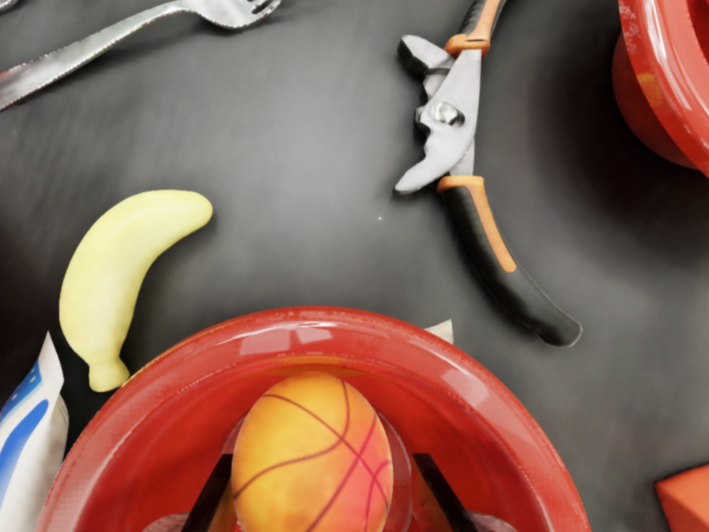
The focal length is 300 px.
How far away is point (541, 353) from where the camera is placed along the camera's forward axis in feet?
0.523

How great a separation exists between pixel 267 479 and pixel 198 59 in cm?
18.1

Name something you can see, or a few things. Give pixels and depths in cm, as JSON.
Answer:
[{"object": "pliers", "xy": [449, 151], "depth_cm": 14.1}, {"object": "orange ball", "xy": [331, 509], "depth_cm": 8.1}, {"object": "utensil", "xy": [231, 3], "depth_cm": 13.8}, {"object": "yellow banana toy", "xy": [101, 254], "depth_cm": 10.1}]

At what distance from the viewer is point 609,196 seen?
0.167 meters

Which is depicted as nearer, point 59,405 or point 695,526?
point 59,405

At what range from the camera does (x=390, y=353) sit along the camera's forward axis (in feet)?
0.310

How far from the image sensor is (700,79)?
111 mm

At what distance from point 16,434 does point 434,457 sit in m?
0.162

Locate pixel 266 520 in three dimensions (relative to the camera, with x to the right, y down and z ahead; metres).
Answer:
(-0.026, 0.071, 0.081)

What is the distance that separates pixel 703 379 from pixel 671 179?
0.097m

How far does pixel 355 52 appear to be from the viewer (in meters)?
0.150

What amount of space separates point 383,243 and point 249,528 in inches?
4.61

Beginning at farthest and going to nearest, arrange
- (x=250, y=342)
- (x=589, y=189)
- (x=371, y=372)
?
(x=589, y=189), (x=371, y=372), (x=250, y=342)

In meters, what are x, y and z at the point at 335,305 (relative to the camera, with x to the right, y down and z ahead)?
(-0.013, 0.019, 0.145)

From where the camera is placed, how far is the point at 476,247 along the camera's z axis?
142mm

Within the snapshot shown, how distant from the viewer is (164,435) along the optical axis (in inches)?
3.87

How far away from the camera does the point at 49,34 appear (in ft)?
0.414

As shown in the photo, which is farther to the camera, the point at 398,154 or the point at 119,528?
the point at 398,154
